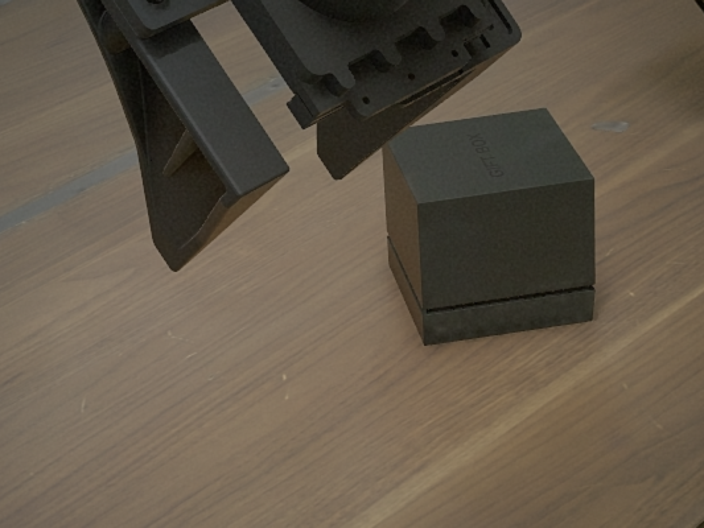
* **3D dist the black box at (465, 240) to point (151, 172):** 38.9 cm
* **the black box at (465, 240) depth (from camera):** 99.5 cm
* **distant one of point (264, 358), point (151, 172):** point (264, 358)
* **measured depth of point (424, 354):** 101.2 cm
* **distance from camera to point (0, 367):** 102.6 cm
